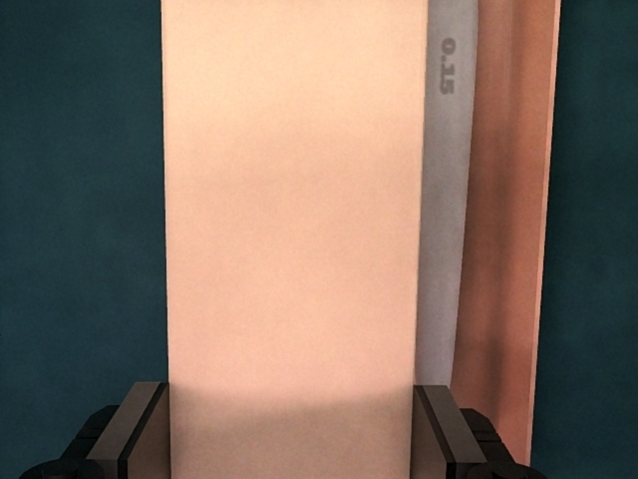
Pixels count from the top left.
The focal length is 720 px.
Tell me the distance from the viewpoint to the spot at pixel (290, 58). 5.3 inches.
How far is the spot at pixel (150, 174) from where the picture was taken? 7.7 inches.
Identify whichever of the spot at pixel (444, 477) and the spot at pixel (582, 110) lies farther from the camera. The spot at pixel (582, 110).
For the spot at pixel (91, 8) and the spot at pixel (263, 154), which is farther from the camera? The spot at pixel (91, 8).
Estimate how far the spot at pixel (444, 477) lies from the spot at pixel (290, 58) in the physical scene. 3.1 inches.
Distance of the spot at pixel (482, 135) from the lens? 7.6 inches.
